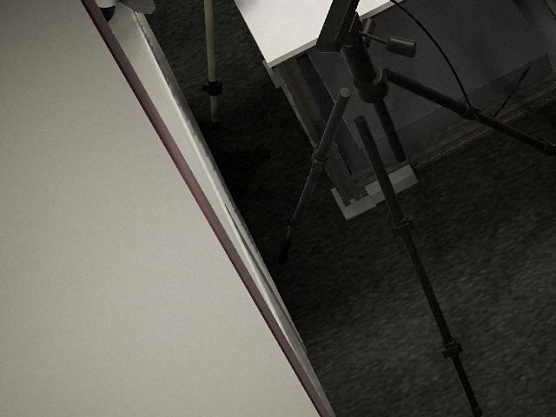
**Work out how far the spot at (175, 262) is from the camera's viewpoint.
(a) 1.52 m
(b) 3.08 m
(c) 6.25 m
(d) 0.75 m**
(b)

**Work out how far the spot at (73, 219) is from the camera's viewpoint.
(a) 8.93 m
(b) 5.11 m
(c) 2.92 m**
(c)

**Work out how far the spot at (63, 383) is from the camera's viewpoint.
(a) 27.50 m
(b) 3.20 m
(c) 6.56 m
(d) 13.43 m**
(b)

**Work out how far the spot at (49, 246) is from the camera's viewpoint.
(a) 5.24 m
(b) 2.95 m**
(b)

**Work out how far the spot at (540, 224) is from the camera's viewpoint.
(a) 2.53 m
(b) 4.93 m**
(b)

